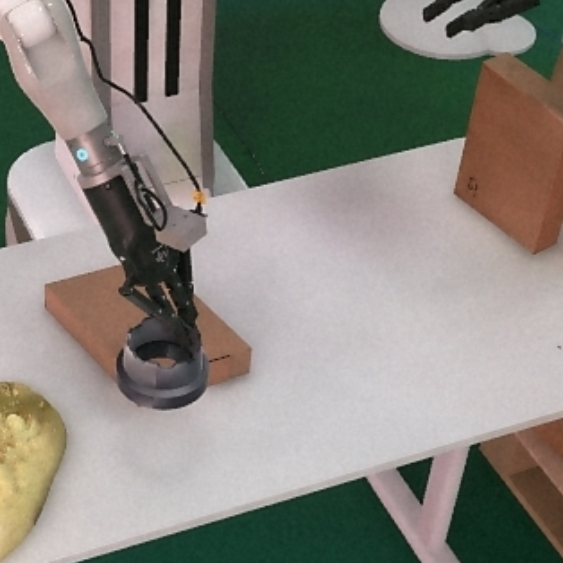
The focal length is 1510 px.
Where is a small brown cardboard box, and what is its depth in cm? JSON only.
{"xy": [502, 156], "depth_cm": 223.2}
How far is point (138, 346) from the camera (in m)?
1.934
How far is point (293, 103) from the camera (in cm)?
372.9
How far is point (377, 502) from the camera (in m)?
2.841
